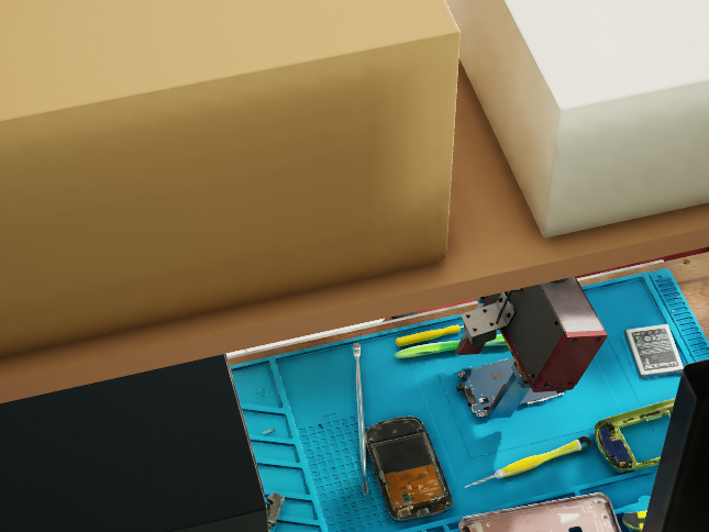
Prompt: Give me the range from the camera to the phone screen assembly seen at x=407, y=486.
Response: 1.49 m

Prompt: Give me the range from the camera to the metal spudger seen at x=359, y=402.
Response: 1.55 m

Prompt: Give me the range from the camera to the yellow screwdriver seen at x=555, y=453.
Response: 1.51 m

Prompt: Give me the range from the camera to the phone battery seen at x=650, y=345.
Response: 1.59 m

Prompt: Give me the range from the camera to point x=620, y=442.
Response: 1.51 m

Prompt: Give me the range from the camera to point x=410, y=112.
Response: 0.73 m

Prompt: Quick one: point x=256, y=290 or point x=503, y=466, which is farther out from the camera?
Response: Point x=503, y=466

